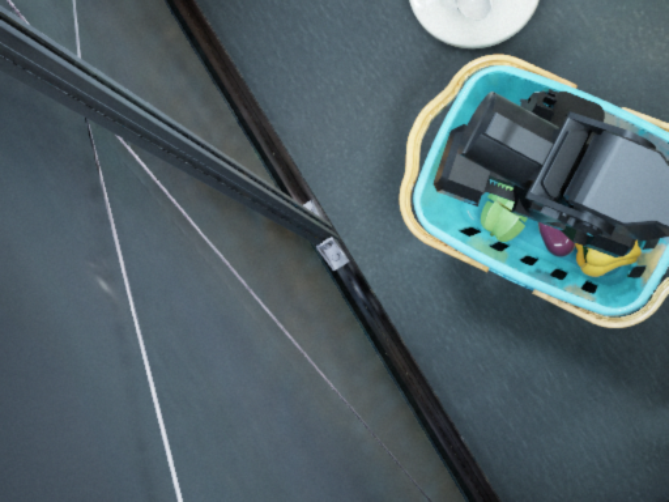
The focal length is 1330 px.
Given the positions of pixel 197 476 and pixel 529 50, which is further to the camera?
pixel 529 50

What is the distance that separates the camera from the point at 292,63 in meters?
1.41

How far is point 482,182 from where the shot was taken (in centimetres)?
114.8

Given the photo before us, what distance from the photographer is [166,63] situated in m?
1.16

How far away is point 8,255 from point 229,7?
0.96 metres

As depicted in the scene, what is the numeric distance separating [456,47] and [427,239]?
24.8cm

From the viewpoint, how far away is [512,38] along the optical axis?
1365mm

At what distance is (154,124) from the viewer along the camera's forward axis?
0.79 metres

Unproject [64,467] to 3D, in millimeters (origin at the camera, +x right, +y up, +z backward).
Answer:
(-89, -71, -437)

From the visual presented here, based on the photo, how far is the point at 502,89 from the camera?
1.27m

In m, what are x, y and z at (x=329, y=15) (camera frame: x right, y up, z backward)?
(-0.005, 0.250, -1.404)

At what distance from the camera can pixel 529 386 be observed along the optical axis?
1324 millimetres

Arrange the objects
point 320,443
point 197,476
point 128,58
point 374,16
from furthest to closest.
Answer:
1. point 374,16
2. point 128,58
3. point 320,443
4. point 197,476

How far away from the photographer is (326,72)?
1399 mm

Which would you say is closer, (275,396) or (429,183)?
(275,396)

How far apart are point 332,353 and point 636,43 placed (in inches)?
19.87

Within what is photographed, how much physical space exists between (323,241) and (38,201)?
78.0 centimetres
